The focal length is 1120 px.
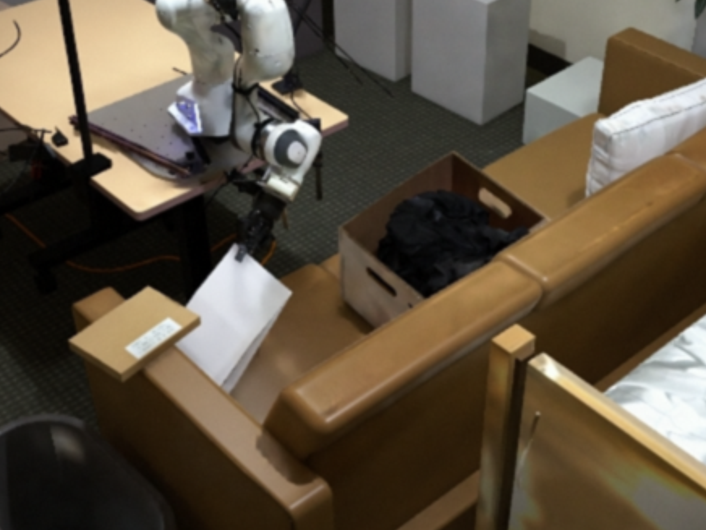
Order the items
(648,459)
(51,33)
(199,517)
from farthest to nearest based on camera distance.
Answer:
1. (51,33)
2. (199,517)
3. (648,459)

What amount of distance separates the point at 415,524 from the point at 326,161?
195.9 centimetres

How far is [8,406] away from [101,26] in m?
1.184

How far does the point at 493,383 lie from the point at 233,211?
84.40 inches

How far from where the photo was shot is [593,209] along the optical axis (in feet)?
8.144

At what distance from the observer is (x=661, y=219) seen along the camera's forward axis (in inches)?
99.35

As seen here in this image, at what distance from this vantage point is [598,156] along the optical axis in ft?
9.384

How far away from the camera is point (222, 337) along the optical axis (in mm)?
2573

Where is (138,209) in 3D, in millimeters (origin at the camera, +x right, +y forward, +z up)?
(-515, 2683, 132)

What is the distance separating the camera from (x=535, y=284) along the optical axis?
7.533 ft

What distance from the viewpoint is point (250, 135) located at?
100.82 inches

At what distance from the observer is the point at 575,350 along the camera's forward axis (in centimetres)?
266.7

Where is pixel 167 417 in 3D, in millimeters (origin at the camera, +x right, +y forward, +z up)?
(-385, 2321, -316)

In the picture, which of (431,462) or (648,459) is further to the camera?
(431,462)

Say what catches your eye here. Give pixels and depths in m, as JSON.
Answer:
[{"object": "sofa back cushion", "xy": [549, 255], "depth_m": 2.362}, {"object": "light grey rectangular block", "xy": [465, 23], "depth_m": 4.169}]

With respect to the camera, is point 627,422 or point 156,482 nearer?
point 627,422

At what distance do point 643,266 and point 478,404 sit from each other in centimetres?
54.8

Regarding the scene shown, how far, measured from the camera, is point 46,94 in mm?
3120
